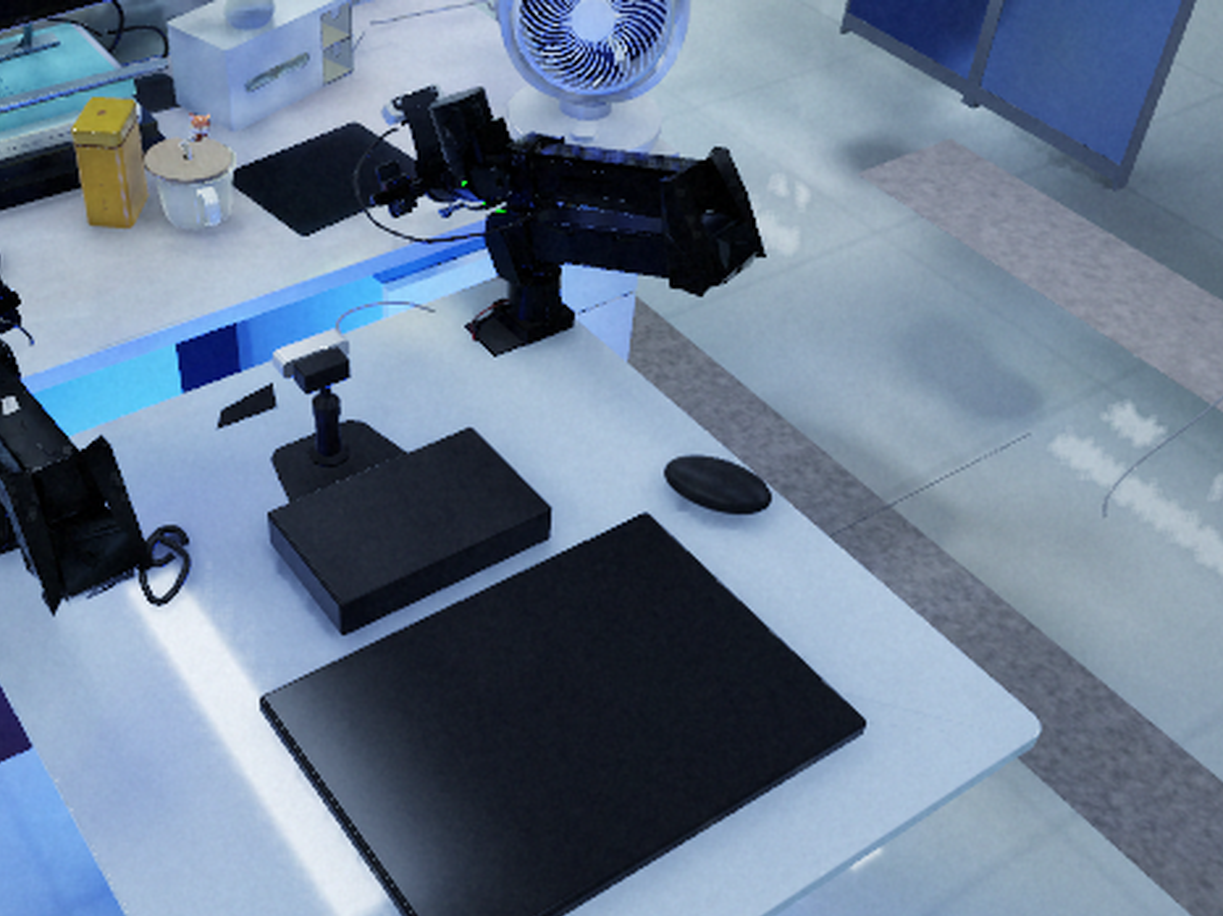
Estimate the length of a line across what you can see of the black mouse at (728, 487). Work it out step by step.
Real span: about 10.6 cm
Edge pixels: (664, 471), (771, 498)
Apparent span = sqrt((771 - 664)^2 + (498 - 471)^2) = 110 px
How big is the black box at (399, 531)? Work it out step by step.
Real span: about 23.4 cm
Edge pixels: (297, 577), (521, 477)
Apparent span = sqrt((521 - 297)^2 + (577 - 477)^2) = 245 px
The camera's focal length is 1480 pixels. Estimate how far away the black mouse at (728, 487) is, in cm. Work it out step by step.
Depth = focal length * real span / apparent span = 1480 * 10.6 / 110 = 142.6 cm
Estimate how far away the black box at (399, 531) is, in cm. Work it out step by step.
Depth = focal length * real span / apparent span = 1480 * 23.4 / 245 = 141.4 cm
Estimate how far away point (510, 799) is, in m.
1.172
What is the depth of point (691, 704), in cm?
124.5
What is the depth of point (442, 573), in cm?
134.3
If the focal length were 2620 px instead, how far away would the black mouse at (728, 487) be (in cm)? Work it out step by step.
Depth = focal length * real span / apparent span = 2620 * 10.6 / 110 = 252.5 cm
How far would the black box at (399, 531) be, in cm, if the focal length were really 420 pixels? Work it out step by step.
Depth = focal length * real span / apparent span = 420 * 23.4 / 245 = 40.1 cm
